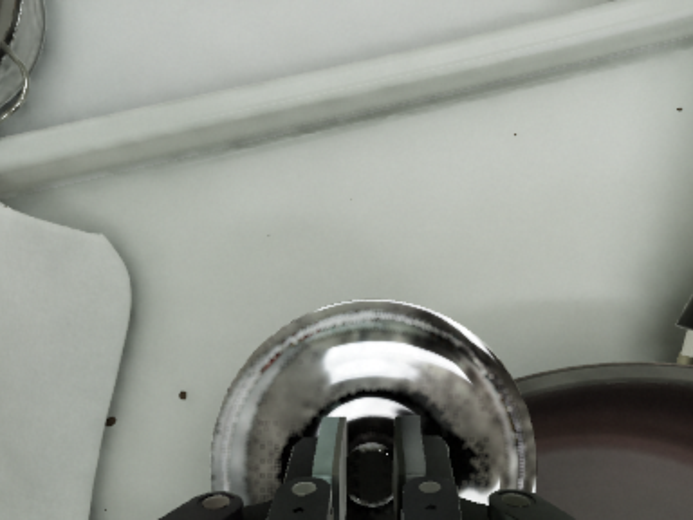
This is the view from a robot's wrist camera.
What is the true 3D distance from the spot at (614, 403) to the spot at (213, 192)?
A. 18.6 cm
B. 40.2 cm
C. 8.7 cm
D. 4.0 cm
A

Depth to the spot at (426, 116), please.
A. 31.3 cm
B. 61.3 cm
C. 119.9 cm
D. 16.0 cm
A

The spot at (213, 192) or the spot at (278, 443), farther from camera?
A. the spot at (278, 443)
B. the spot at (213, 192)
B

Estimate the camera's range to the spot at (293, 401).
A. 9.8 cm
B. 21.3 cm
B

How far off is the spot at (120, 508) from whoever took this picture?
A. 31.2 cm
B. 15.2 cm
A

Which is closer to the camera if you compare the spot at (453, 437) and the spot at (614, 403)?
A. the spot at (614, 403)
B. the spot at (453, 437)
B

